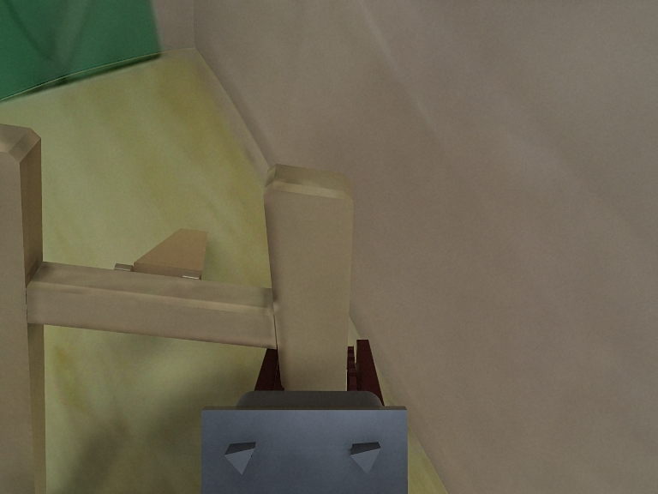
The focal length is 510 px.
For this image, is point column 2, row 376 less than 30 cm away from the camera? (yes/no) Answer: yes
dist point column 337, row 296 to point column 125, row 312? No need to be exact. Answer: 5 cm
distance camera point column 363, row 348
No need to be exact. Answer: 16 cm
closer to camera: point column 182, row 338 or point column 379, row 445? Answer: point column 379, row 445
